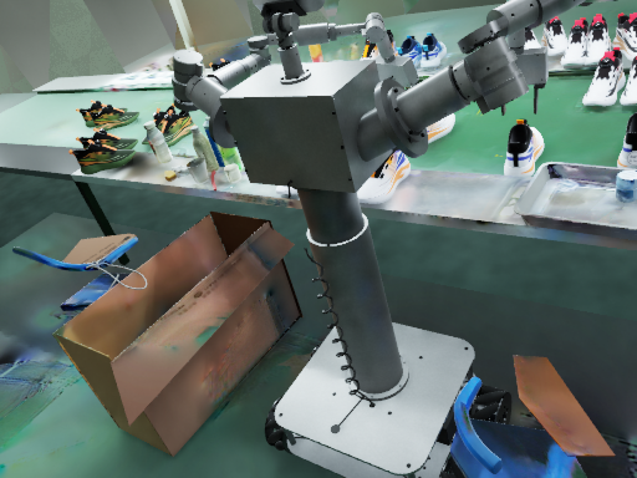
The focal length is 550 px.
Could you work out the distance between the steel tray seen at [551, 202] and pixel [342, 105]? Answer in a sentence.
The straight-line distance between the steel tray seen at [551, 202] and pixel [342, 105] is 68 cm.
What depth would a depth sensor at the camera report for the brown cardboard box seen at [228, 308]? Answer in a sentence.
The brown cardboard box seen at [228, 308] appears at a camera distance of 194 cm.
Is the gap between the camera and the steel tray seen at [551, 202] smaller than 81 cm? (Y/N)
N
From the viewpoint of this shot, is pixel [342, 105] under 52 cm away? (Y/N)
N
What's the range from the camera to pixel [217, 357]? Answer in a sentence.
By my estimate, pixel [217, 357] is 205 cm from the camera.
